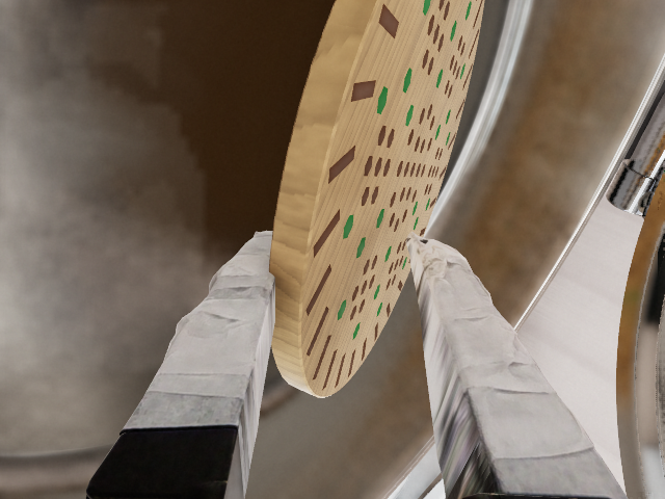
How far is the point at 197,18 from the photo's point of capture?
12.4cm

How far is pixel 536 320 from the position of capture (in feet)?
1.568

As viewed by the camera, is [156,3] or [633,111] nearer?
[156,3]

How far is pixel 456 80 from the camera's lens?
0.627 feet

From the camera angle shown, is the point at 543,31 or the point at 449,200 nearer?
the point at 543,31

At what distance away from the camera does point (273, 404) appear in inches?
9.49

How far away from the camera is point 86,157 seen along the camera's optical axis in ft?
0.396

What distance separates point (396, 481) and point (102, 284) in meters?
0.157

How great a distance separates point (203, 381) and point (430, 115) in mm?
126

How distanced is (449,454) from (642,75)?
0.205 m

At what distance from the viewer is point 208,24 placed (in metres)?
0.127

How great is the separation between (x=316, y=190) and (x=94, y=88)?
0.205ft

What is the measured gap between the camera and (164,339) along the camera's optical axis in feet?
0.567

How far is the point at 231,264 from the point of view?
0.106 metres

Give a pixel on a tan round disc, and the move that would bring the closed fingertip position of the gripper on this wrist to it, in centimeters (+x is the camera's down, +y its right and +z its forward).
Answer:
(387, 52), offset (-4.2, 0.8, -1.9)

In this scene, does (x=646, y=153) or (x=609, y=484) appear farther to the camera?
(x=646, y=153)

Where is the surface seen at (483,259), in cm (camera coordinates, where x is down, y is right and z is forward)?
(0.5, 8.3, 26.6)

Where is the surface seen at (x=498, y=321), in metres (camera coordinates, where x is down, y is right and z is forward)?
(0.014, 0.033, 0.096)
